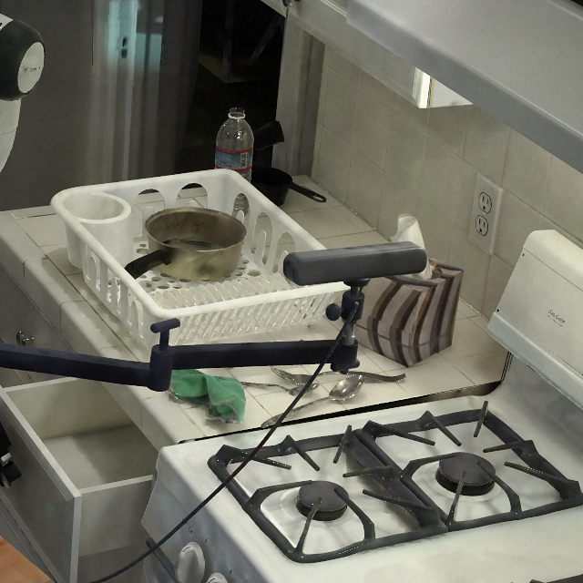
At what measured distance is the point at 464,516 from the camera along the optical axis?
8.262 ft

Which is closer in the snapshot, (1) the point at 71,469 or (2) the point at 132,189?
(1) the point at 71,469

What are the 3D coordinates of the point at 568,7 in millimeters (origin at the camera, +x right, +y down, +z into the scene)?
(319, -326, 2148)

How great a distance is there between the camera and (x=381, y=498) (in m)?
2.441

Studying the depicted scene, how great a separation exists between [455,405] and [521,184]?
0.361 m

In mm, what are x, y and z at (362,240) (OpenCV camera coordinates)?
(121, -86, 3196)

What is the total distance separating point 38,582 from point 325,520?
0.393m

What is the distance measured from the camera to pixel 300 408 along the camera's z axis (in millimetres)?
2645

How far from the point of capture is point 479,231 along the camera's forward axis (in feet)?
9.664

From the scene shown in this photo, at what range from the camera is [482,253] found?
2.958 meters

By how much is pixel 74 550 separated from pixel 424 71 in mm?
847

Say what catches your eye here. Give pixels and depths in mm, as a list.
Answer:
- clear water bottle [241, 152]: 3155 mm
- green cloth [227, 390]: 2607 mm
- white dish rack [107, 223]: 2916 mm
- small metal pan [196, 232]: 3081 mm
- stove grate [352, 445]: 2592 mm

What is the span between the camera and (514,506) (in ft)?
8.152

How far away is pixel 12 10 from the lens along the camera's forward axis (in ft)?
13.426

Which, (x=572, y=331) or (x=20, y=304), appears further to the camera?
(x=20, y=304)

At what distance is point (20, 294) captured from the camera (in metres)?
3.076

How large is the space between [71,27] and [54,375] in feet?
4.602

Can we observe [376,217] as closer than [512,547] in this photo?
No
